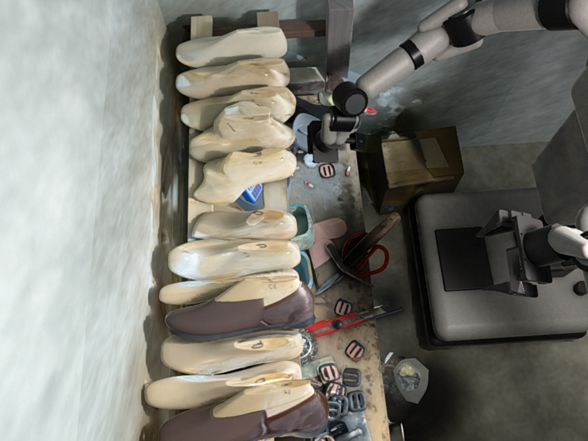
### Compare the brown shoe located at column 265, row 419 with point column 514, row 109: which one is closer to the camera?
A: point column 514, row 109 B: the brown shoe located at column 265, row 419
B

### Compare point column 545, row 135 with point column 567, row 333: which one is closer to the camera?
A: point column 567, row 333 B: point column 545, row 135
A

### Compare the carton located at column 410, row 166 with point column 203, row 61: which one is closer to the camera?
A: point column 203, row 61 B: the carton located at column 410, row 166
A

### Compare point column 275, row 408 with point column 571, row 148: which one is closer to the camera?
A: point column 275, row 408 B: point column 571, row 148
A

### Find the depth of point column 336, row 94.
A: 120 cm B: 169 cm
A

